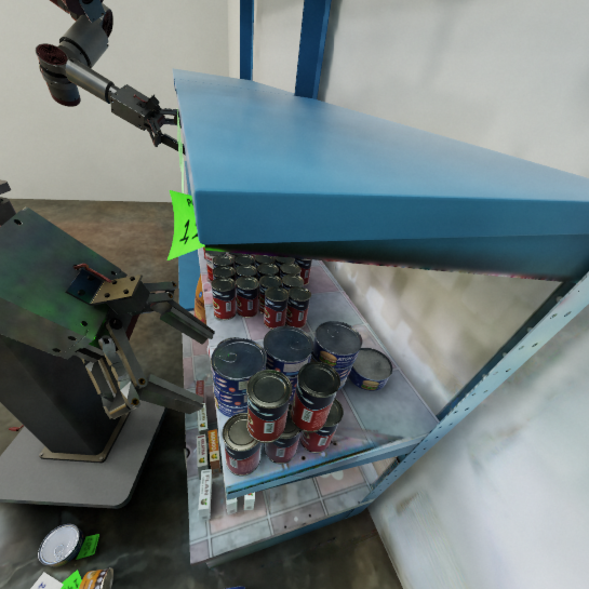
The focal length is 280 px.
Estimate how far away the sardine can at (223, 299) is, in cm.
65.8
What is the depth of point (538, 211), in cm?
19.6
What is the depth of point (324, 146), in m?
0.239
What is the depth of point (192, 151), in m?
0.169
